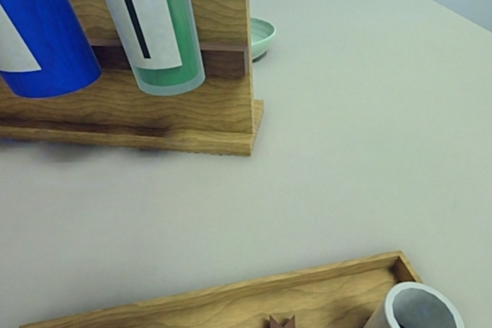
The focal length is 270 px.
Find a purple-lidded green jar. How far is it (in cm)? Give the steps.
Location: (155, 45)
Edges: (120, 38), (194, 24)
Size in pixels = √((194 - 120)² + (38 - 24)²) = 75 px
True size ≈ 3.6 cm
Depth = focal length × true size / size in pixels = 270 × 3.6 / 75 = 13.0 cm
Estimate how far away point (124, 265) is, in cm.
14.3
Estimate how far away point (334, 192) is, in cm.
18.3
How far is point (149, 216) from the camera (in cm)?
16.8
